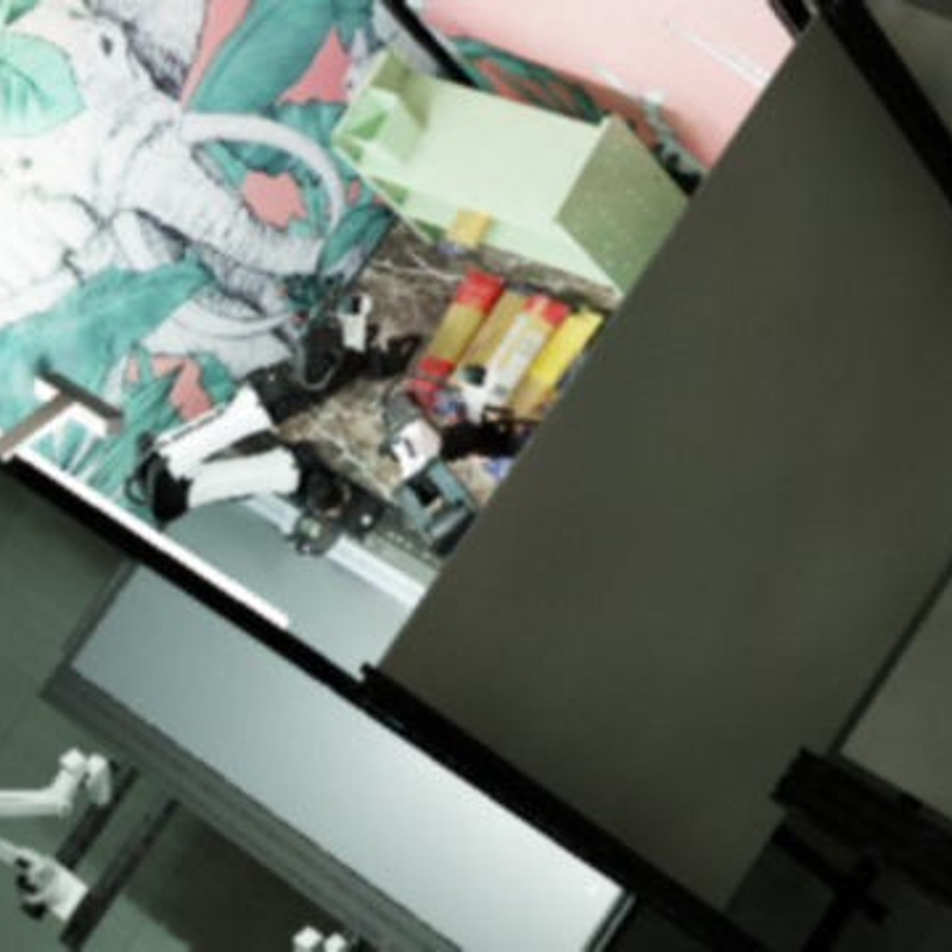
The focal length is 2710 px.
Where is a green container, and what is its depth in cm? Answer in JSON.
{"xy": [387, 133], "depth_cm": 442.1}
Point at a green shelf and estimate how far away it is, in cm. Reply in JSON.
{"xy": [601, 207], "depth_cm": 425.1}
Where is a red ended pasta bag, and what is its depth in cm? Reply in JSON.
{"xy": [472, 308], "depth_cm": 460.0}
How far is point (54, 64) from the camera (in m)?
4.22
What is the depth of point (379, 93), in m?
4.46
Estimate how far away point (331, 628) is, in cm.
448.8
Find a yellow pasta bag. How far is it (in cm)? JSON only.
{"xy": [535, 390], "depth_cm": 444.3}
